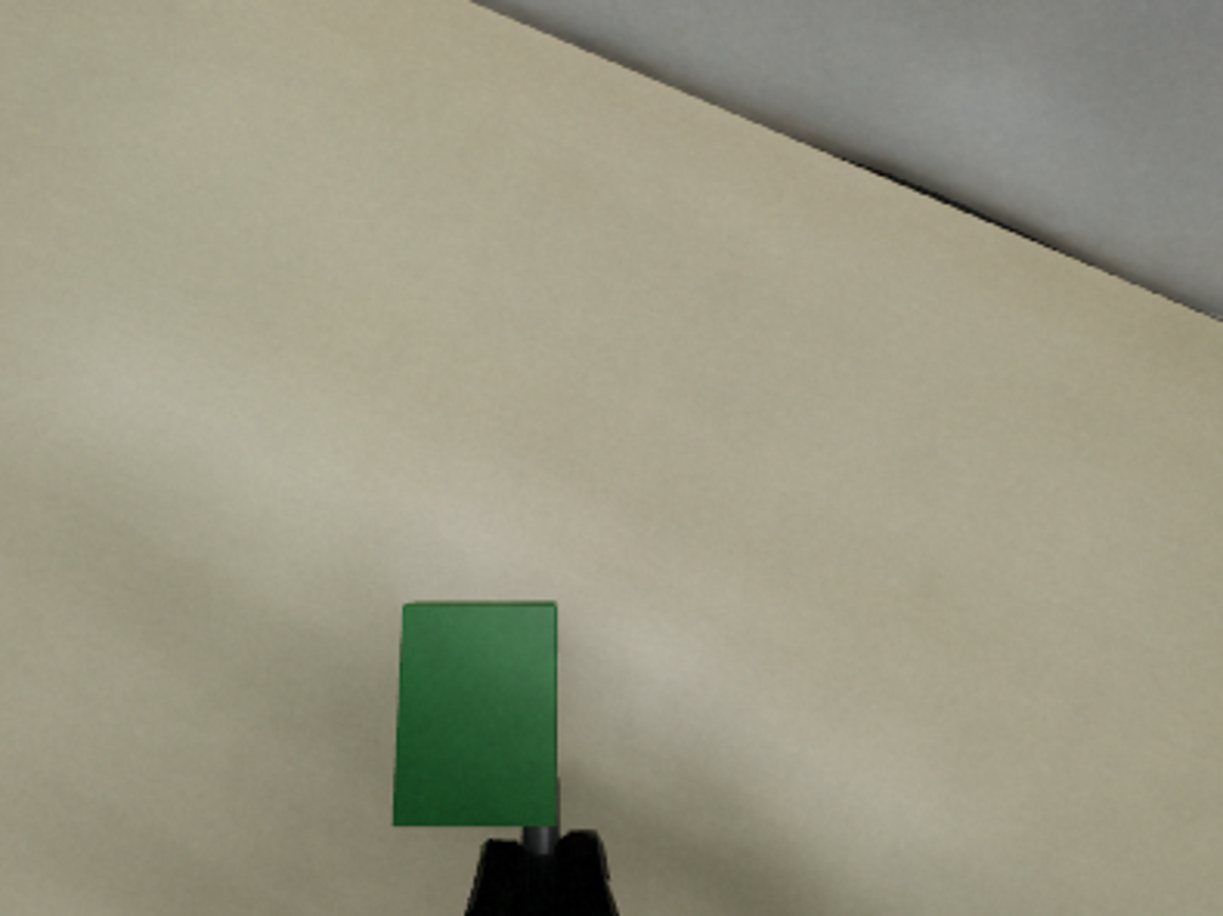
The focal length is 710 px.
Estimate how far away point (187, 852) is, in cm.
18.7
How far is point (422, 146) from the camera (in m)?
0.242
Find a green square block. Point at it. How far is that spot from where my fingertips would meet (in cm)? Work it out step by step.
Where the fingertips would meet: at (540, 884), depth ≈ 9.9 cm
Green square block: at (478, 648), depth ≈ 10.0 cm
Forward = object depth - fingertip depth = 10.0 - 9.9 = 0.1 cm
Right of the fingertips ≈ -0.9 cm
Down from the fingertips ≈ -3.3 cm
Distance = √(forward² + right² + down²) = √(0.1² + (-0.9)² + (-3.3)²) = 3.4 cm
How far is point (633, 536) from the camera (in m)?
0.215
